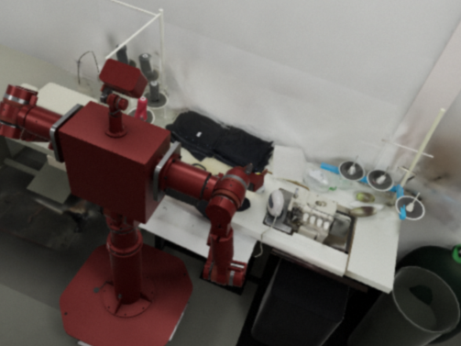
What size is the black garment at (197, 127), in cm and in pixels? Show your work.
True size ~ 20.8 cm
Endpoints: (181, 120), (219, 136)
Size in pixels = sqrt((219 - 181)**2 + (136 - 120)**2) = 41 px
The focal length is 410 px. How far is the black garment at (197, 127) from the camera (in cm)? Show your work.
Distance = focal length * true size / size in pixels = 410 * 20.8 / 41 = 208.0 cm
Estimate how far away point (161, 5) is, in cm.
184.0
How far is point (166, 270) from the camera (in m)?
2.143
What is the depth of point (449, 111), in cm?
167.7
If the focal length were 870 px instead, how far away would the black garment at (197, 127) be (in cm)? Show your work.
Distance = focal length * true size / size in pixels = 870 * 20.8 / 41 = 441.4 cm
